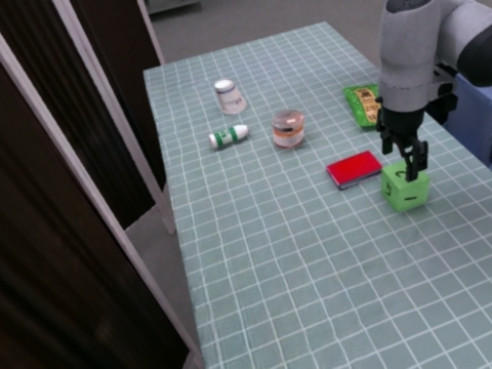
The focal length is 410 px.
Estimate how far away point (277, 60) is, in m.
1.417
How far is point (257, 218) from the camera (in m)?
0.905
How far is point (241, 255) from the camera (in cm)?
83.8
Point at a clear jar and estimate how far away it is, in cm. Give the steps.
Position in the image: (287, 138)
Opposite edges: (273, 139), (303, 136)
Span in pixels = √((303 - 273)² + (139 - 136)²) = 30 px
Physical span ≈ 7.5 cm
Depth = focal length · physical span / span in pixels = 410 · 7.5 / 30 = 102.5 cm
